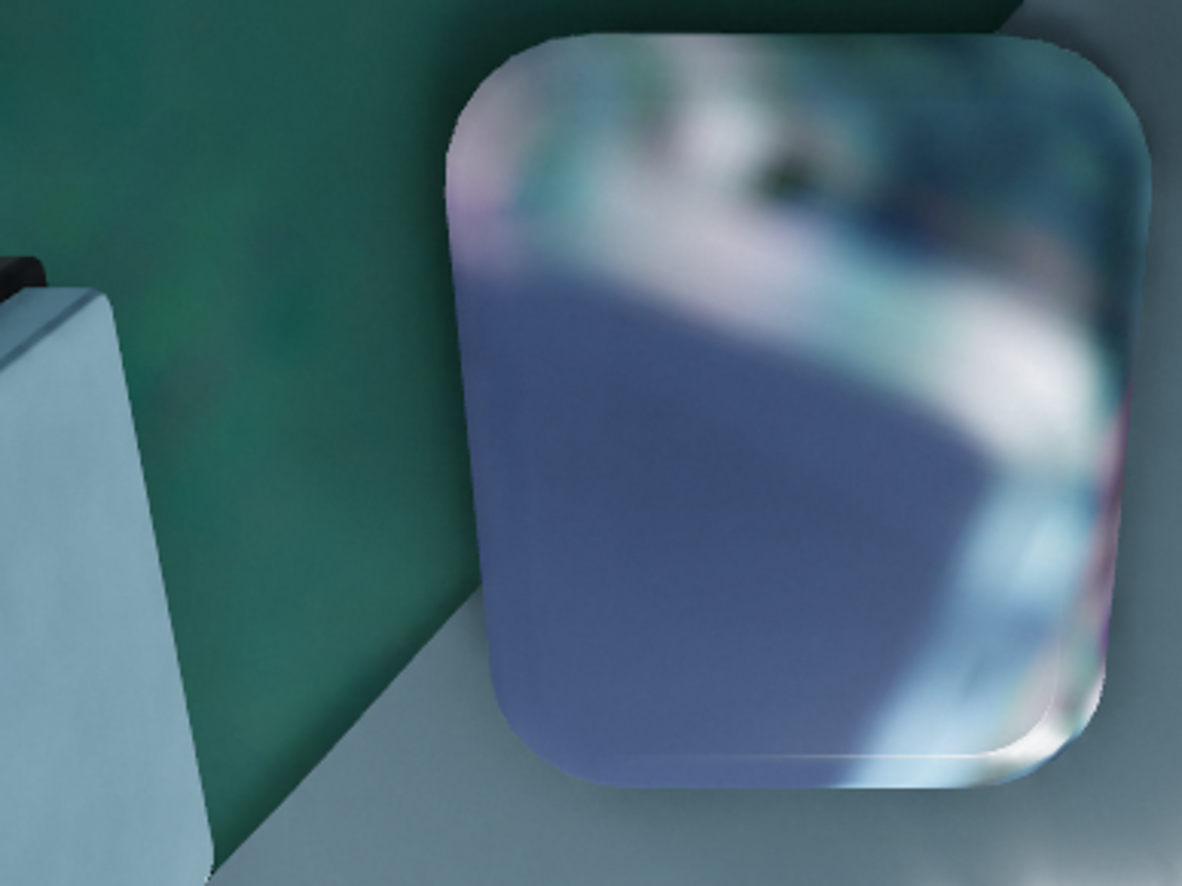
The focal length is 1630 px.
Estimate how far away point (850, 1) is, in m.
0.087
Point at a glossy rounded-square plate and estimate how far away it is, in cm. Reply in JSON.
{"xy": [783, 432], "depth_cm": 9.2}
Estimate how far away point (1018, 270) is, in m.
0.088
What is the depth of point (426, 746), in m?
0.105
